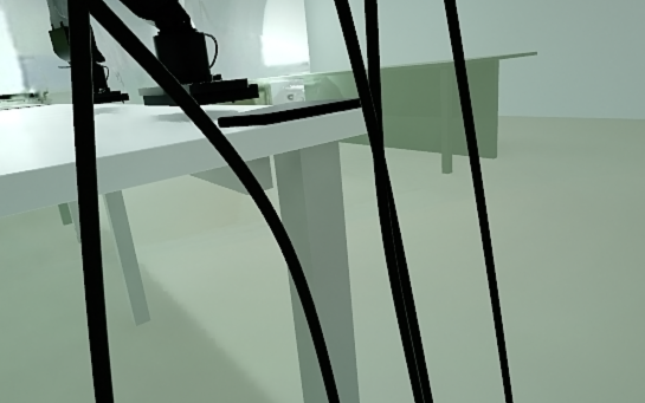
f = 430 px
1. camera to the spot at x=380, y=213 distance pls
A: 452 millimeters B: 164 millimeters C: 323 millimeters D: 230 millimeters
B: 164 millimeters
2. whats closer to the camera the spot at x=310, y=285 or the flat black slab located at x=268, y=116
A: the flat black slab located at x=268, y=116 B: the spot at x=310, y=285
A: the flat black slab located at x=268, y=116
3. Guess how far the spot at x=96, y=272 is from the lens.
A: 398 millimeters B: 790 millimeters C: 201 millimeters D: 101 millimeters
D: 101 millimeters
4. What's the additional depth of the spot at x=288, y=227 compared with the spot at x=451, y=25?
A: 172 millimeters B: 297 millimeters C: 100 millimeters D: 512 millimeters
B: 297 millimeters
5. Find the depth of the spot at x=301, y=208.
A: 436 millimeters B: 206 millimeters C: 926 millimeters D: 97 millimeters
A: 436 millimeters
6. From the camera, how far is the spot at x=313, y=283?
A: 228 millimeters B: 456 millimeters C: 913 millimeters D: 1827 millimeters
B: 456 millimeters
